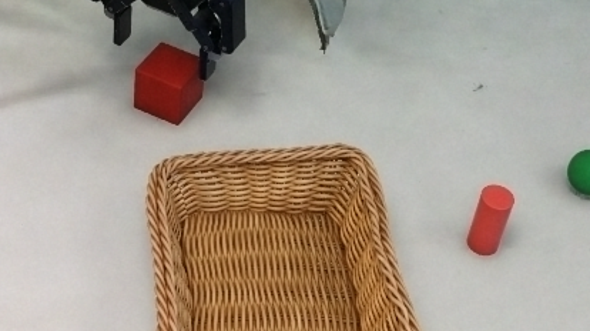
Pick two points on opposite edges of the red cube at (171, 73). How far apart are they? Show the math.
Real size ~ 6.9 cm
Opposite edges: (154, 116), (182, 49)
Size in pixels = sqrt((182 - 154)**2 + (116 - 49)**2) = 73 px
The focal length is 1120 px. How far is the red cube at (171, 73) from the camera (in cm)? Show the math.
Depth = focal length * real size / size in pixels = 1120 * 6.9 / 73 = 105.9 cm
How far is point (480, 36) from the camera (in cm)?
123.7
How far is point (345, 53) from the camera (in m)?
1.181
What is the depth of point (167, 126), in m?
1.066
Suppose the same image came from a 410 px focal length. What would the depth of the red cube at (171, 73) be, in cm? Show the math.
Depth = focal length * real size / size in pixels = 410 * 6.9 / 73 = 38.8 cm
